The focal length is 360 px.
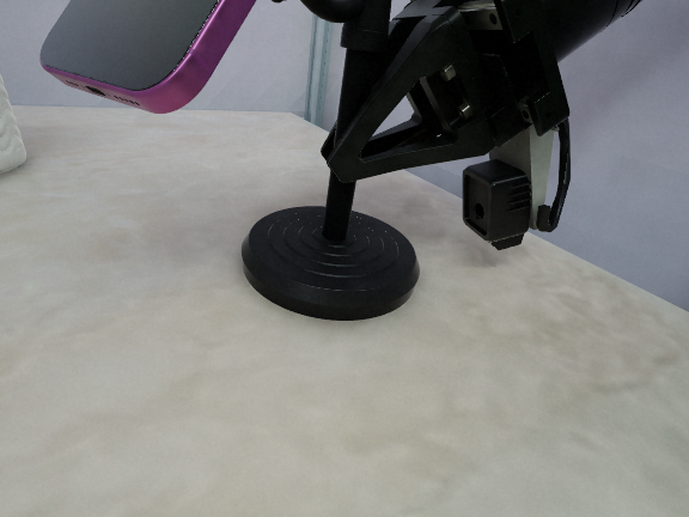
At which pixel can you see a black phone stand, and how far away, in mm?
(347,273), 198 mm

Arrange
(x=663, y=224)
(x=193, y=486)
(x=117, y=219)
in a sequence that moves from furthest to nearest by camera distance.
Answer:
1. (x=663, y=224)
2. (x=117, y=219)
3. (x=193, y=486)

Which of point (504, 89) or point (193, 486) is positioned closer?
point (193, 486)

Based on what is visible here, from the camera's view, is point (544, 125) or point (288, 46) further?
point (288, 46)

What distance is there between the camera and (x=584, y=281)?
271 mm

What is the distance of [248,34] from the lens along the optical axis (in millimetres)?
596

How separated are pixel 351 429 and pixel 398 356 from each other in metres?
0.048

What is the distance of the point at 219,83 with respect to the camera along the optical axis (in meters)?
0.607

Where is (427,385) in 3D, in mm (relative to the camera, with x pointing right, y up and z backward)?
(37, -57, -165)

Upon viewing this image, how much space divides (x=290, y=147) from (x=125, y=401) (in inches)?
14.96

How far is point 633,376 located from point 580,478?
0.272 ft

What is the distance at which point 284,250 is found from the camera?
209 millimetres

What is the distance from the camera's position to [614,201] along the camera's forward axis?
0.357 m

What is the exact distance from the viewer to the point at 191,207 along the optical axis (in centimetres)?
27.9

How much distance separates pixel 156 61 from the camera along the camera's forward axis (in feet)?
0.281

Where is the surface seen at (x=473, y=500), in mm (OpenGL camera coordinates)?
(43, -83, -125)

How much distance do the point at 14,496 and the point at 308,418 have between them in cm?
9.1

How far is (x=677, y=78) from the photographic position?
1.000 ft
